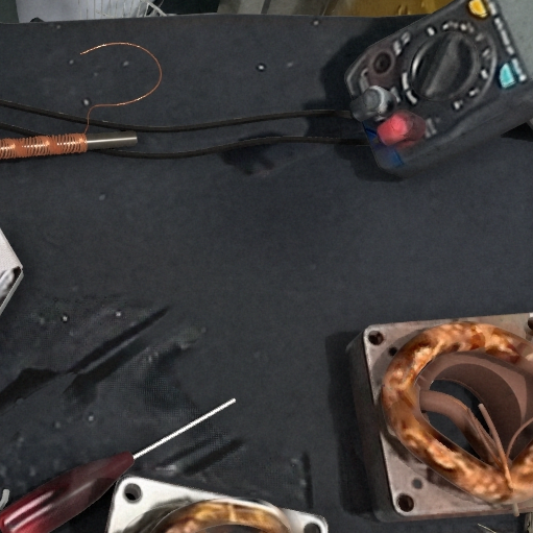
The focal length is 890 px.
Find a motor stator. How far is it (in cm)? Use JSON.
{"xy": [464, 355], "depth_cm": 36.0}
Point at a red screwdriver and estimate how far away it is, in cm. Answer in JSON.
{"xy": [48, 505], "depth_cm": 34.2}
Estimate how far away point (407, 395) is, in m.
0.337
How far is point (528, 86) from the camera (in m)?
0.361
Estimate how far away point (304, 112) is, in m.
0.433
